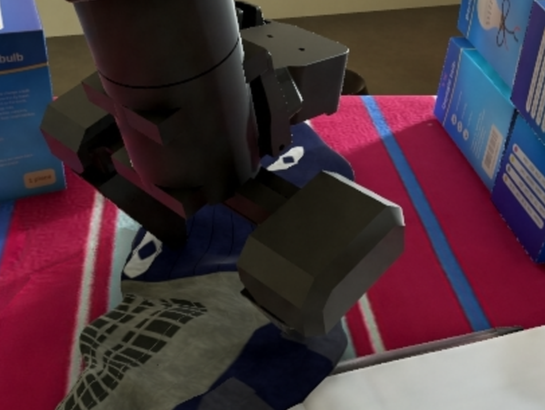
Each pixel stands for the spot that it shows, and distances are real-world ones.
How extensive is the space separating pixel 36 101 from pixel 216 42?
0.21 m

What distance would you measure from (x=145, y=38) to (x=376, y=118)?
34.7 centimetres

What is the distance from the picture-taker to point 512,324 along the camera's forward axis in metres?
0.38

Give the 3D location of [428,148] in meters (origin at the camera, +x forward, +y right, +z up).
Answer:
(0.518, 0.118, 0.043)

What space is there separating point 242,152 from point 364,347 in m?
0.14

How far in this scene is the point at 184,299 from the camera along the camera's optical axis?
366 mm

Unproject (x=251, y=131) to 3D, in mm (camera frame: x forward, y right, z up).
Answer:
(286, -9, 31)

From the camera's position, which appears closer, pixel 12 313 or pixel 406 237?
pixel 12 313

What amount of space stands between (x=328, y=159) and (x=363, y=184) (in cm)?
3.0

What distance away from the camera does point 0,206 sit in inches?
17.45

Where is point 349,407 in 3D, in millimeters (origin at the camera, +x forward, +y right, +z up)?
(318, 35, -92)

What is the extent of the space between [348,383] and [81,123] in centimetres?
17.7

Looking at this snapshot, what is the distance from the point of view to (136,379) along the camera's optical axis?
0.31 meters

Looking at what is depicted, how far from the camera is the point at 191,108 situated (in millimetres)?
253

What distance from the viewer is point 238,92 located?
10.46 inches

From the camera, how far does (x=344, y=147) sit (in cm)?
51.6

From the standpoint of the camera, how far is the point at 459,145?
51.7 centimetres

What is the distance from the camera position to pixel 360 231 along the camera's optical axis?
0.26m

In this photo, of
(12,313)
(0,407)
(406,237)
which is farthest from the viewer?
(406,237)

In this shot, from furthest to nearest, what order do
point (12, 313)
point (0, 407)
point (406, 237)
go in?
point (406, 237), point (12, 313), point (0, 407)

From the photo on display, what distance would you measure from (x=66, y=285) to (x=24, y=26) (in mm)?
152
